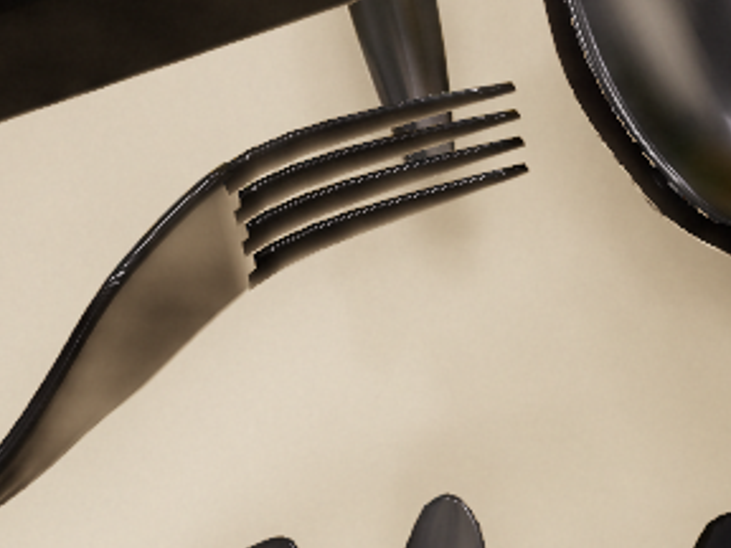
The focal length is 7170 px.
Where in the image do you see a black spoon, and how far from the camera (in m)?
(717,77), 0.669 m

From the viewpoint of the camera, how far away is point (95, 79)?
54.7cm

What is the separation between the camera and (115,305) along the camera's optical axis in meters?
0.65

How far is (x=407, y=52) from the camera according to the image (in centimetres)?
70.4

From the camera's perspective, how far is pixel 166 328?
2.180 ft

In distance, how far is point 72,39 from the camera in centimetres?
54.0

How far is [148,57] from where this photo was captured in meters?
0.55

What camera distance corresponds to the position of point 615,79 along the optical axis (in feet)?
2.18

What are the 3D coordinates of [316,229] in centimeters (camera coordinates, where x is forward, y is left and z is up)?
(67.0, 0.5, 0.4)

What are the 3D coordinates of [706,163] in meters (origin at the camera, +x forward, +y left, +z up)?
(0.663, -0.032, 0.010)

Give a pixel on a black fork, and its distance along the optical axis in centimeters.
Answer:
[151,326], 66.1 centimeters

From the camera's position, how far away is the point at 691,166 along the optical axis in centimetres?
66.2
